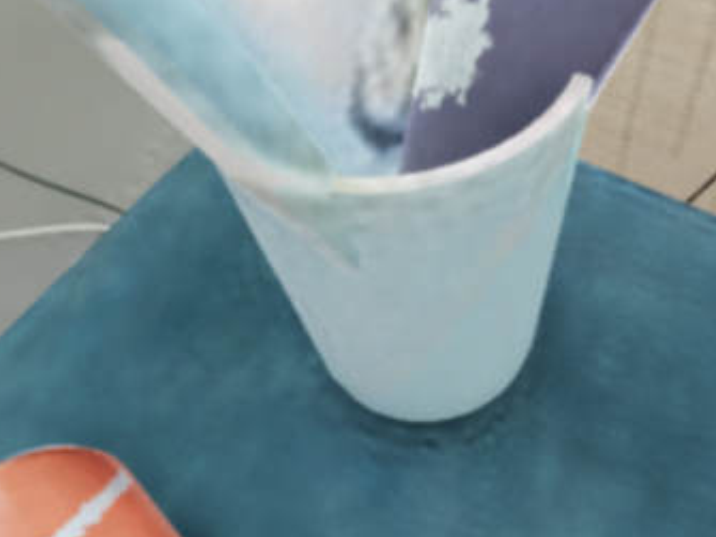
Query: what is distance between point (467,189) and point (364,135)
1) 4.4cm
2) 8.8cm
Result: 2
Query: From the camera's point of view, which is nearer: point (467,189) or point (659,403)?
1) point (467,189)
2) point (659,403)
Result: 1
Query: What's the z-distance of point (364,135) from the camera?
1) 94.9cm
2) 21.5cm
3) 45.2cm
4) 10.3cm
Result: 2
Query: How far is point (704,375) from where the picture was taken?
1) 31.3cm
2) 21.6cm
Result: 2
